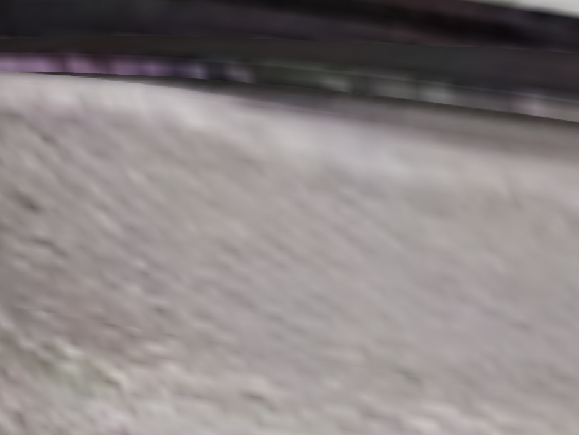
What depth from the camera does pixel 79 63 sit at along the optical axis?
2.801 feet

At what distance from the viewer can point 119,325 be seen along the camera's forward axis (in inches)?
34.68

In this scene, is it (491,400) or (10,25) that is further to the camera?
(10,25)

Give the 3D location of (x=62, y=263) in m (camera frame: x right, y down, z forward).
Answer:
(-0.082, 0.017, 0.888)

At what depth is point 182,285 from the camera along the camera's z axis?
86.6 centimetres

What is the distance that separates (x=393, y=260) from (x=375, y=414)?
56 mm

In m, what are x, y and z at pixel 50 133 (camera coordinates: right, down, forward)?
(-0.084, -0.030, 0.864)

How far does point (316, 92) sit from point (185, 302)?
9.6cm

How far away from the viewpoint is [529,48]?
2.619 ft

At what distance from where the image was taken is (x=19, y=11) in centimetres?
87.8

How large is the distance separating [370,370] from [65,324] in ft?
0.401

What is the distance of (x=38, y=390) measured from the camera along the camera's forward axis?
2.949 ft

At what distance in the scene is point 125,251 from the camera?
2.864 feet

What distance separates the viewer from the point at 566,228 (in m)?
0.787

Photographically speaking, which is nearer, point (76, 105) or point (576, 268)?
point (576, 268)

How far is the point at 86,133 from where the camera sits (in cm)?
85.7

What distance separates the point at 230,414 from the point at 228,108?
0.111 m

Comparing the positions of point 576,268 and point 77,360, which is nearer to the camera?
point 576,268

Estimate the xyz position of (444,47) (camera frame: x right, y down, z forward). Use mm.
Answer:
(51, -56, 807)

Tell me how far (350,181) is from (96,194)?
102mm

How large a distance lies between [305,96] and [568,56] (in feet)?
0.300
